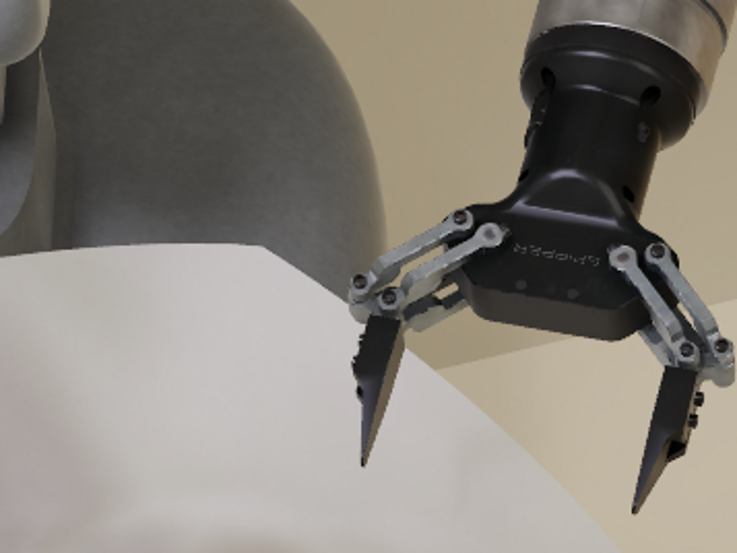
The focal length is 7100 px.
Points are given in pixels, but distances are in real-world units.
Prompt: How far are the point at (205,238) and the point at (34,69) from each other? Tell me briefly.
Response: roughly 0.4 feet

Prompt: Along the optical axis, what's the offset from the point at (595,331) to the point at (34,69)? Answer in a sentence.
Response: I'd say 2.3 feet.

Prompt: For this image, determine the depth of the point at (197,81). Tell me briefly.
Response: Depth: 11.5 feet.

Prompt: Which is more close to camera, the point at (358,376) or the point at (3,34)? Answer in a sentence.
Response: It looks like the point at (358,376) is nearer.

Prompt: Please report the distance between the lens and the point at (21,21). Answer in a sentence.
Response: It's roughly 10.3 feet from the lens.

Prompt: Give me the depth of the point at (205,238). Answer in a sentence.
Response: The depth is 11.2 feet.

